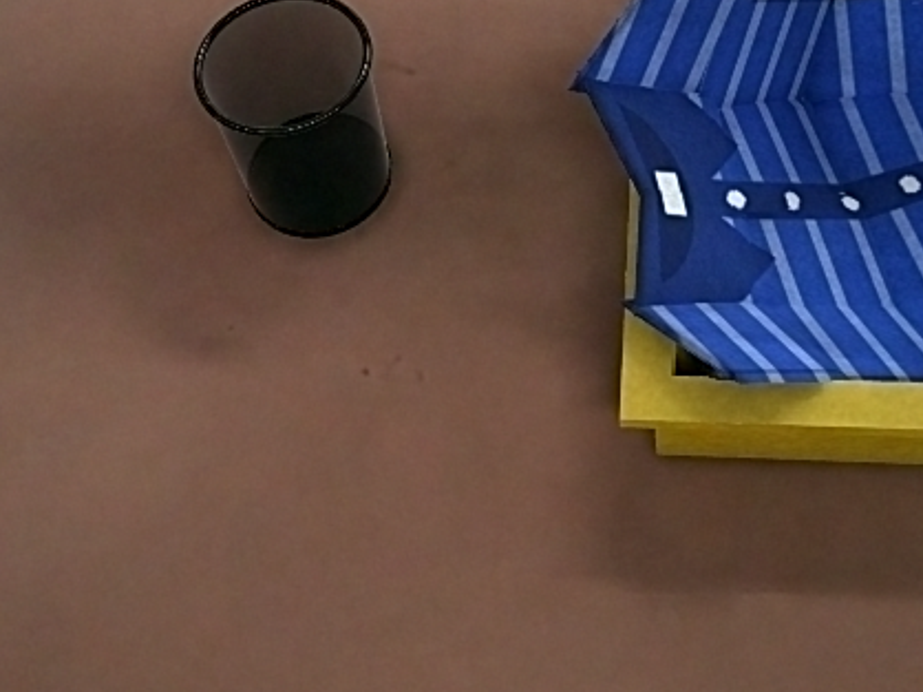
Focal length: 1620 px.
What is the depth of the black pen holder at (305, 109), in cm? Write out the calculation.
Actual size ~ 8.0 cm
Edges: (221, 128), (377, 101)
Size in the image = sqrt((377 - 221)**2 + (128 - 101)**2) = 158 px
Distance = focal length * actual size / size in the image = 1620 * 8.0 / 158 = 82.0 cm
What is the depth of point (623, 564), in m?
0.739
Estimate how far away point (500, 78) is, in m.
0.901
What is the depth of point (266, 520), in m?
0.776
